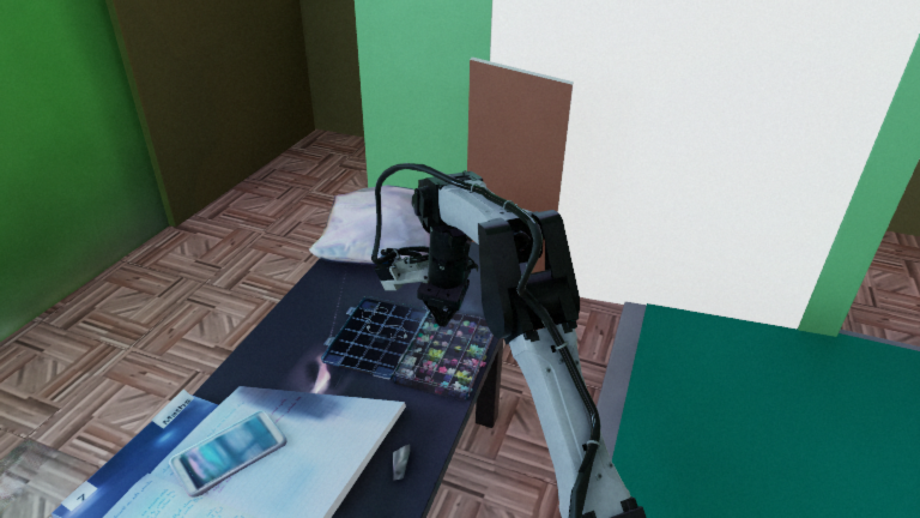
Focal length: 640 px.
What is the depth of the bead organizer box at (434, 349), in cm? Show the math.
True size ≈ 26.1 cm
Opposite edges: (342, 326), (486, 362)
Size in the image = √((486 - 342)² + (362 - 326)²) = 148 px
Depth = focal length · true size / size in the image = 640 · 26.1 / 148 = 112.9 cm
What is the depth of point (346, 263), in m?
1.263
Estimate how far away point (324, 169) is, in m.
2.559
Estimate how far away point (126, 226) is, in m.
2.015
